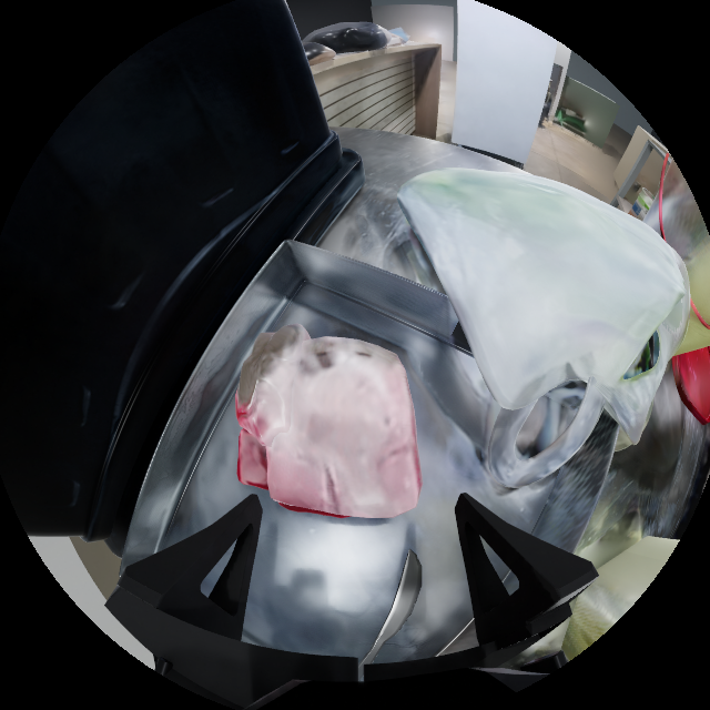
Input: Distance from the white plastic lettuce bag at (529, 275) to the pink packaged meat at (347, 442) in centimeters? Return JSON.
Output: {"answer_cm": 14.9}
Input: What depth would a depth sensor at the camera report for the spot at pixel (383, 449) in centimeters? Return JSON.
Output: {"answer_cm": 14.6}
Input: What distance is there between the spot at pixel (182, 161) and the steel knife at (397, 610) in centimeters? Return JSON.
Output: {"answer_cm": 36.9}
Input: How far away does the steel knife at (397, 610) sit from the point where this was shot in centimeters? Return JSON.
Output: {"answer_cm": 13.4}
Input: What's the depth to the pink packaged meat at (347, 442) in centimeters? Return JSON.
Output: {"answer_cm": 15.1}
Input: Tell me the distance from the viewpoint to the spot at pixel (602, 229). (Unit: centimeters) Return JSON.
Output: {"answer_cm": 8.7}
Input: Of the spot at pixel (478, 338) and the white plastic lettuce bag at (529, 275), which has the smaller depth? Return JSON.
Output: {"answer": "white plastic lettuce bag at (529, 275)"}
